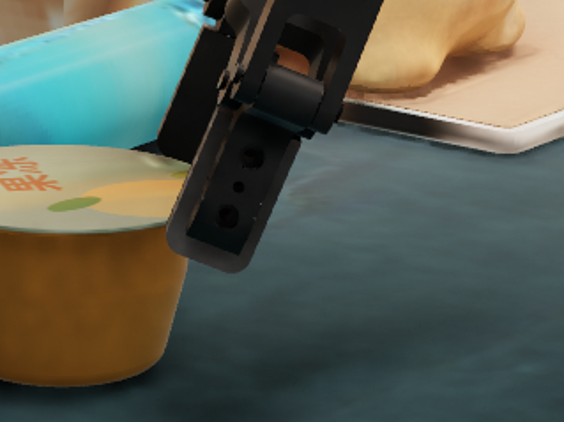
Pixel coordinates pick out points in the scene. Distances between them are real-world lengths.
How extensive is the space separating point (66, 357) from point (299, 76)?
0.108 metres

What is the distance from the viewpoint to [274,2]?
76.0 centimetres

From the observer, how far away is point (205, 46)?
0.879 meters

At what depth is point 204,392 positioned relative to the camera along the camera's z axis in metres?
0.835

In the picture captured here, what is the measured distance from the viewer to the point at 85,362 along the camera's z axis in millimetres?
828

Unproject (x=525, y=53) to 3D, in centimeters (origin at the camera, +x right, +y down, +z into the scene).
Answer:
(8.8, -5.7, 117.4)

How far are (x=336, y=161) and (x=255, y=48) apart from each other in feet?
0.982

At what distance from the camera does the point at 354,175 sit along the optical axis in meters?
1.043

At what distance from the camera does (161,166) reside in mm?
864

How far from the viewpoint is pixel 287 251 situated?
37.77 inches

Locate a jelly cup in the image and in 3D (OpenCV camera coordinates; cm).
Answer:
[75,334], at (-5.2, 3.1, 82.3)

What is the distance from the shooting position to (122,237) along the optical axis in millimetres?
816

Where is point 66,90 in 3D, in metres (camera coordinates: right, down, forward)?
(-0.066, -0.037, 1.003)
